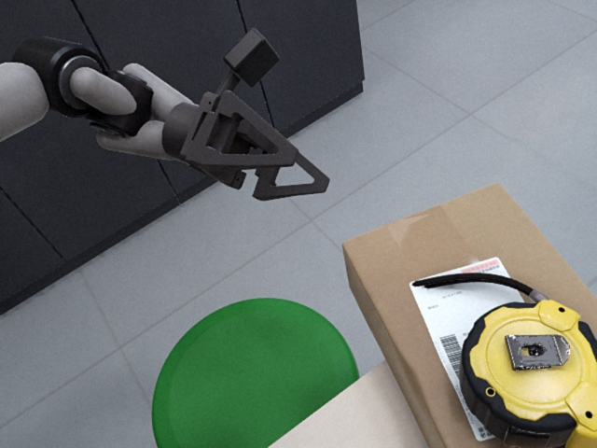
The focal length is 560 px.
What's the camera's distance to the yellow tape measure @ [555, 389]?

0.34 m

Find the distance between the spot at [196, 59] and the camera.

1.40 m

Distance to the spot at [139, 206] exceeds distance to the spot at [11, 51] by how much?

0.43 m

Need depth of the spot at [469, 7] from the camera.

2.03 m

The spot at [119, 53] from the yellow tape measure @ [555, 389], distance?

1.19 m

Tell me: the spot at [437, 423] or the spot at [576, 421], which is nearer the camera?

The spot at [576, 421]

